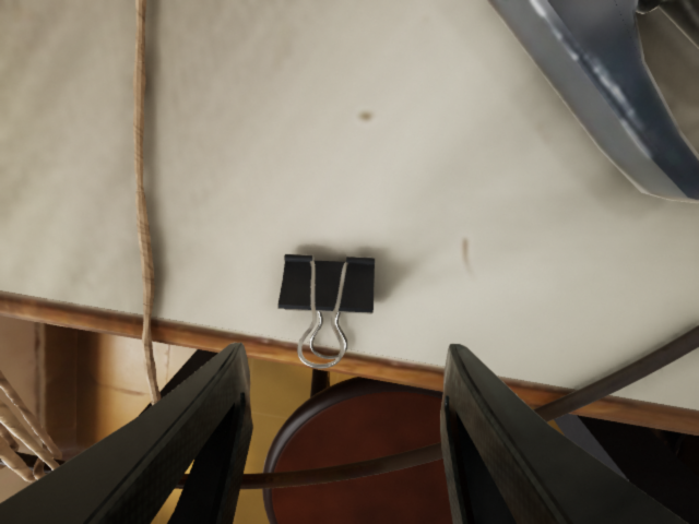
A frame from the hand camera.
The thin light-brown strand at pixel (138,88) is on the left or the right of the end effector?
Left.
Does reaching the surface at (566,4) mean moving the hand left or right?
Right.
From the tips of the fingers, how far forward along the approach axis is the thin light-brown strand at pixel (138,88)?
67 millimeters.
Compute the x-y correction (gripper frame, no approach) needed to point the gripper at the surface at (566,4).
56 millimeters right, 77 millimeters up.
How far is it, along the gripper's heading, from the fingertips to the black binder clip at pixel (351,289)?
39 millimeters.
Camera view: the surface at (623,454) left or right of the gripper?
Right.
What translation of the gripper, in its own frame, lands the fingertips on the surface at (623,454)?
201 millimeters right, 199 millimeters down, 105 millimeters forward.
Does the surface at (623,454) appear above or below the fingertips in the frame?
Below.
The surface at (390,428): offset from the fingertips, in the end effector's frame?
48 millimeters right, 357 millimeters down, 238 millimeters forward.
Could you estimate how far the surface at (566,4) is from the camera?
101 millimeters.
